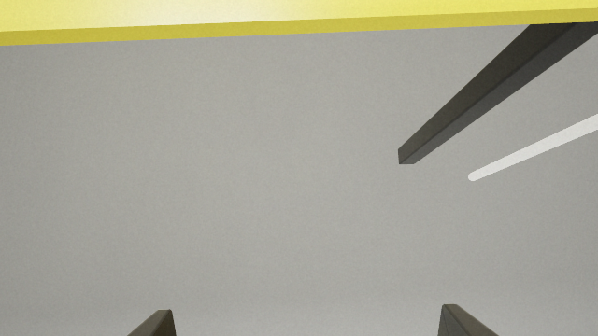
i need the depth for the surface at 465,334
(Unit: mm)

about 87 millimetres

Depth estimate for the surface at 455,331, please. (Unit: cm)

about 9.3 centimetres

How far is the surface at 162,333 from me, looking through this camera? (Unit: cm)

about 9.5 centimetres

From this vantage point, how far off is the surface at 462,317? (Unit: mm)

about 93 millimetres

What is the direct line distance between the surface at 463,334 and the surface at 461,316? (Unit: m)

about 0.006 metres

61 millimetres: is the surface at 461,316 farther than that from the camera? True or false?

true

